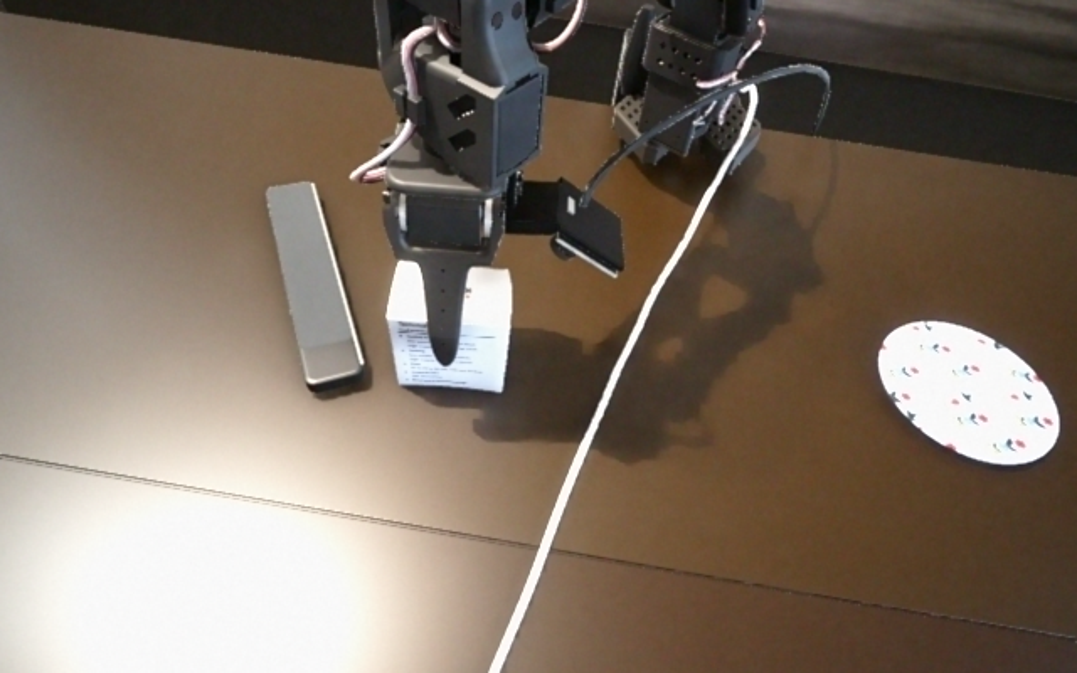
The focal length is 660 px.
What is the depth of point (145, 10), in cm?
101.0
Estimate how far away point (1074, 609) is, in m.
0.31
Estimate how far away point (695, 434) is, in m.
0.35
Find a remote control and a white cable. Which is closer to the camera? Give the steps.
Remote control: at (313, 285), depth ≈ 38.3 cm
White cable: at (502, 655), depth ≈ 27.4 cm
Comparison: 27.4 < 38.3
Answer: white cable
